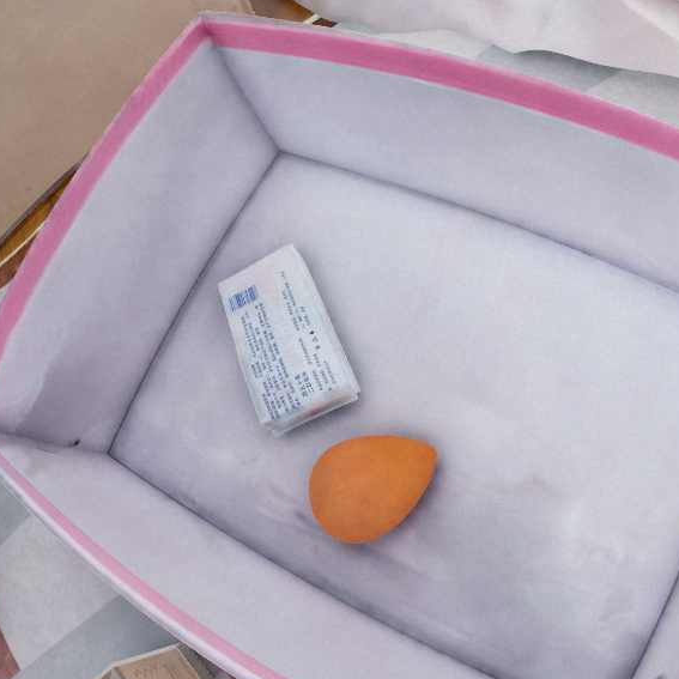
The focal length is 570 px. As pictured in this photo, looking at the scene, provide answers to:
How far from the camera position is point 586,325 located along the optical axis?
9.49 inches

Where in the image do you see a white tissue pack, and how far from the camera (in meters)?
[278, 292], 0.267 meters

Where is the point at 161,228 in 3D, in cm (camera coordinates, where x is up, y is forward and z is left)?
(5.4, 27.0, 8.9)

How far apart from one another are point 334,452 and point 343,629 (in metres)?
0.071

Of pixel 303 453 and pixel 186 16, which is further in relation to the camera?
pixel 186 16

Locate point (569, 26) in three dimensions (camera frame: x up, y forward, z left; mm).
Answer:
(183, 274, -124)

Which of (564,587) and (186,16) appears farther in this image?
(186,16)

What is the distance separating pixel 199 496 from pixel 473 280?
0.170 metres

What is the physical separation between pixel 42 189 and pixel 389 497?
0.340 m

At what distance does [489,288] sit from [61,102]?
1.008ft

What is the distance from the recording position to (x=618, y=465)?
0.720 ft

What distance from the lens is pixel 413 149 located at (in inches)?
9.82

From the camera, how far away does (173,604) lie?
157 mm

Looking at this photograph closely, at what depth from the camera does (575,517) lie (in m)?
0.218

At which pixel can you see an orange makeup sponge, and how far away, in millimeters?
[350, 479], 216 millimeters

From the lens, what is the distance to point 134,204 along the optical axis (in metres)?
0.247

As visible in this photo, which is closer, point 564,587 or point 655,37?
point 564,587

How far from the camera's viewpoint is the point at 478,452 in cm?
23.9

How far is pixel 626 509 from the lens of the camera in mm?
213
